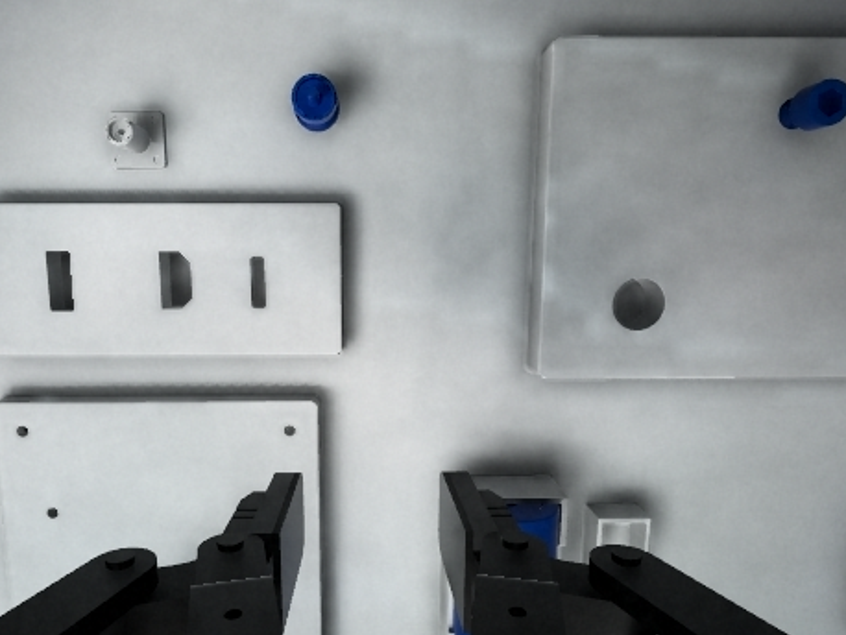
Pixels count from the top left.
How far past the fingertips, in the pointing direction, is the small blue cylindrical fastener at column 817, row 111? 39 mm.
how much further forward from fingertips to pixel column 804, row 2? 68 mm.
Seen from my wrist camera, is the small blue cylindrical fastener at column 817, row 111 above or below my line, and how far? Up 105 mm.
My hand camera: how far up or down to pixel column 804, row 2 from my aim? Up 144 mm.
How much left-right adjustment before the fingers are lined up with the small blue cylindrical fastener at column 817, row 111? Right 127 mm.
